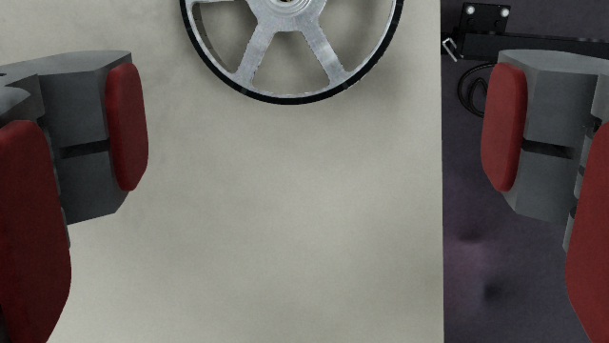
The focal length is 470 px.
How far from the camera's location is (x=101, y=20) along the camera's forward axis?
21.0cm

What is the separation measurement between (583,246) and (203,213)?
20.4cm

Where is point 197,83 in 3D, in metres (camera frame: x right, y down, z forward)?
(-0.050, -0.041, 0.221)

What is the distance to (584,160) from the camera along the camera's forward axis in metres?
0.093

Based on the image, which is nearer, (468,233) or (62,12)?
(62,12)

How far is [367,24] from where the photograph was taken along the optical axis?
207 millimetres

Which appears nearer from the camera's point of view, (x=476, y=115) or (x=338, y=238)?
(x=338, y=238)

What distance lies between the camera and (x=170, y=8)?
0.207m

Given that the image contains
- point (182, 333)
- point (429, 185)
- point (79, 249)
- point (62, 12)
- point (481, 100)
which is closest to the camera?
point (62, 12)

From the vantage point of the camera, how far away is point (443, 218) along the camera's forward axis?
46.16 inches

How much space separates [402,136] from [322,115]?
0.040m

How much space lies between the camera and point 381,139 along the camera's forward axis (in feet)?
0.757

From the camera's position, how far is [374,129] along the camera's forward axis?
229mm

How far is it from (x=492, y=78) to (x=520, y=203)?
0.038 m

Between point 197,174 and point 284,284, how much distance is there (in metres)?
0.082

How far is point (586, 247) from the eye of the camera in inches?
2.85

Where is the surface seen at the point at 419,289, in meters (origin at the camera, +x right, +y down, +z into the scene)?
(0.065, 0.067, 0.271)
